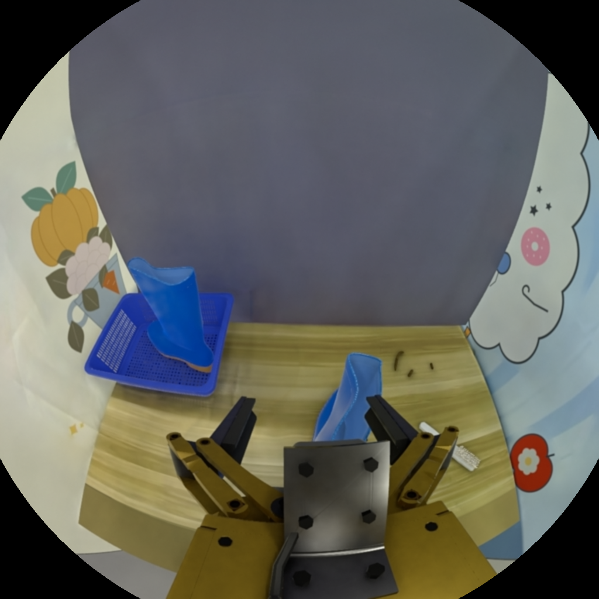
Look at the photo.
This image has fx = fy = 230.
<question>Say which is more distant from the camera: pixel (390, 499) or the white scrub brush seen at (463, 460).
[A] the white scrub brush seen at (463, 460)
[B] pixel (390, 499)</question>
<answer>A</answer>
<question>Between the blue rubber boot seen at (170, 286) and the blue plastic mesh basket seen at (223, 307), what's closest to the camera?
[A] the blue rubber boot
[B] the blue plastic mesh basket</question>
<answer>A</answer>
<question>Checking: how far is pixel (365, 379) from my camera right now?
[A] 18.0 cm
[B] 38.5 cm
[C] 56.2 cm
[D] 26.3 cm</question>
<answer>D</answer>
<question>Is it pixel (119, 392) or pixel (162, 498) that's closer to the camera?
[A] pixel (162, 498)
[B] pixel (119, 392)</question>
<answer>A</answer>
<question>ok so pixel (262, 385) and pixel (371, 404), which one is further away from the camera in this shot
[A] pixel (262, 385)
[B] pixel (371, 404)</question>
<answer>A</answer>
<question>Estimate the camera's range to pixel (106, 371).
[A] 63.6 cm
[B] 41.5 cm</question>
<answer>B</answer>
